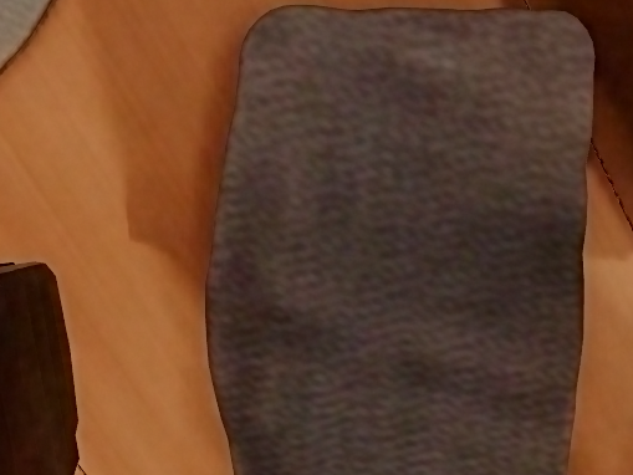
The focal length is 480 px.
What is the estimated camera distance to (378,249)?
9.2 centimetres

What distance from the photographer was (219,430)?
0.417 ft

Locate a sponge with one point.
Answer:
(342, 286)

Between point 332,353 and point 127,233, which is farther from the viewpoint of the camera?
point 127,233

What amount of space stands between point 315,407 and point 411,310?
0.03 meters

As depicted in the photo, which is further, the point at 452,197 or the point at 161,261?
the point at 161,261

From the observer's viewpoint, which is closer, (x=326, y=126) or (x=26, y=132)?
(x=326, y=126)

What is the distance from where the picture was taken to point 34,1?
0.12 m

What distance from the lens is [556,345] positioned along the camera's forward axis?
0.09 meters

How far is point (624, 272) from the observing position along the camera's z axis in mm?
117

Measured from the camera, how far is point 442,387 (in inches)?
3.73

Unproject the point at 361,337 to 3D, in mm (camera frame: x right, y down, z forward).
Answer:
(9, 20, 94)

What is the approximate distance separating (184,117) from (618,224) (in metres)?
0.11

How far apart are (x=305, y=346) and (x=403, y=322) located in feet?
0.07

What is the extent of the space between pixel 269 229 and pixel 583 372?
0.298 ft

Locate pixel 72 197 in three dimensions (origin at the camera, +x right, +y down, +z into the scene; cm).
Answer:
(-6.0, -1.0, 12.2)

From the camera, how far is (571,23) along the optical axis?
88 millimetres

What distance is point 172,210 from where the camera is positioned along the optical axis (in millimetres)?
122
